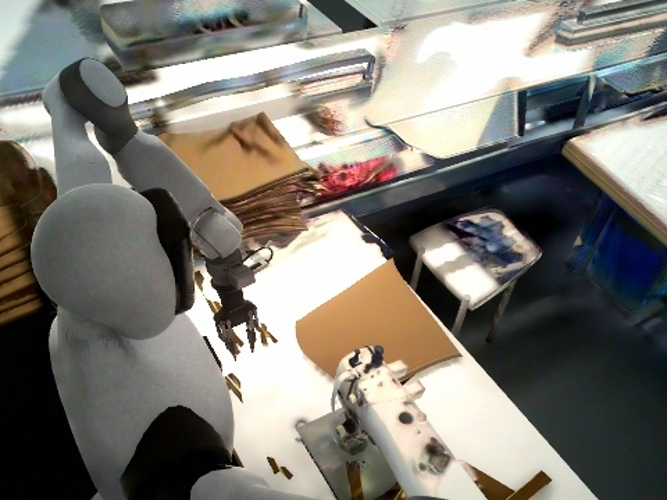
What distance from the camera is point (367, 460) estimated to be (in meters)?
1.390

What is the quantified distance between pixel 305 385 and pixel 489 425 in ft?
1.352

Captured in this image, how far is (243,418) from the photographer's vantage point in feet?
4.696

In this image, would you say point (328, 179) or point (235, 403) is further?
point (328, 179)

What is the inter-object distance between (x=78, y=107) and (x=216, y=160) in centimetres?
65.7

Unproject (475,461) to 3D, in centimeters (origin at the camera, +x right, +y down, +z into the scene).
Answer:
(29.5, 44.0, 141.3)

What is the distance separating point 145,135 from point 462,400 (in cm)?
88.5

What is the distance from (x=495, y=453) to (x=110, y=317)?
0.974 m

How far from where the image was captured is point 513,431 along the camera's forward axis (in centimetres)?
147.6

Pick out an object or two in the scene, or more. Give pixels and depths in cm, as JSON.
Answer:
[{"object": "brown strip", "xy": [353, 475], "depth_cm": 130.8}]

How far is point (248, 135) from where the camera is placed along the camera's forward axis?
1.856 meters

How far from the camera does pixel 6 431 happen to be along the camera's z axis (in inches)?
78.19

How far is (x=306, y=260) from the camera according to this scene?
5.871 ft

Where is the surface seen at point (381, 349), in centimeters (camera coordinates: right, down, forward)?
(8.7, 18.1, 123.3)

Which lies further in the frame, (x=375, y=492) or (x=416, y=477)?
(x=375, y=492)

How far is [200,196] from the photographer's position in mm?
1264

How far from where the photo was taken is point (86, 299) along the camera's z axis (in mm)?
699

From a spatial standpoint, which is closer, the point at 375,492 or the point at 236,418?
the point at 375,492
